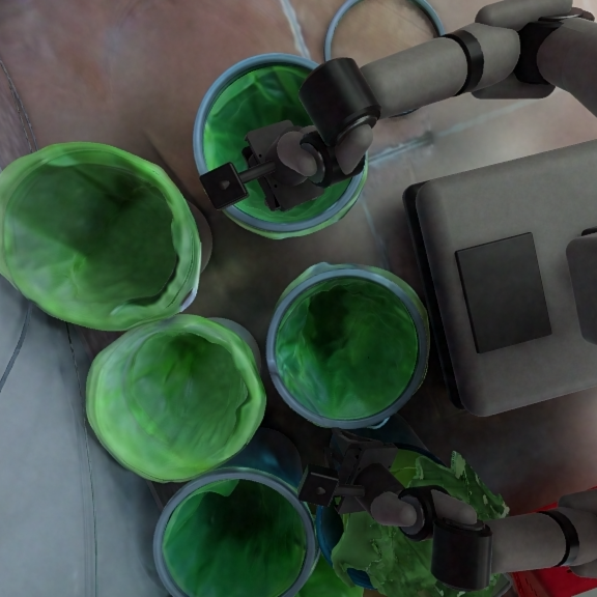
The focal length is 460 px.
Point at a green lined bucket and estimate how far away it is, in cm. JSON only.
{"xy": [200, 417], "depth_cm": 91.7}
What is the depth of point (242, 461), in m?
0.818
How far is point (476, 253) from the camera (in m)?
0.842
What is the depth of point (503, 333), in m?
0.862
